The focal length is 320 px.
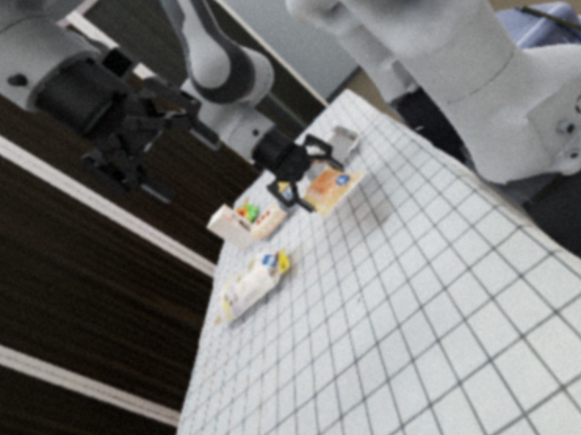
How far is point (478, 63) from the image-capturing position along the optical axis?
286mm

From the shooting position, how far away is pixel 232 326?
81.4 centimetres

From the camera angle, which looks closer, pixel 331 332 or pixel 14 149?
pixel 331 332

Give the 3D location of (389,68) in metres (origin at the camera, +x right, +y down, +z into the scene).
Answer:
(0.253, -0.382, 0.724)

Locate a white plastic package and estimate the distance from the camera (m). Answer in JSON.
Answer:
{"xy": [241, 290], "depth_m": 0.753}

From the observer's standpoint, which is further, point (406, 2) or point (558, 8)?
point (558, 8)

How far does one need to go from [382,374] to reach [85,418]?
1.111 m

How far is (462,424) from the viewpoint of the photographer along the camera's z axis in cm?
31.4

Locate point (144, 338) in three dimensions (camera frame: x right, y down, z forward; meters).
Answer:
(-0.517, 0.419, 1.436)

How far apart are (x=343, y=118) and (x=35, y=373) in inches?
49.52

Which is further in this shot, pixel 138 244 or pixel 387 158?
pixel 138 244

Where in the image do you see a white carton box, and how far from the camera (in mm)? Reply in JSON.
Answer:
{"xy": [235, 226], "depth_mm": 991}

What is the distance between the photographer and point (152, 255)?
4.875 ft

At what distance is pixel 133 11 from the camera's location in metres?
1.487

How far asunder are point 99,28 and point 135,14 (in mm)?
166

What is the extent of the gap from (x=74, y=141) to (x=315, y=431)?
141.2 cm

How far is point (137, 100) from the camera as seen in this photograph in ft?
1.191

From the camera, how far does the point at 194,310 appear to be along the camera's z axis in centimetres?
154.4

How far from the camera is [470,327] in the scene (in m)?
0.347

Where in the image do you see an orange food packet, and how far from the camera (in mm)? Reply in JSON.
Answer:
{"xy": [332, 193], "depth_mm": 580}
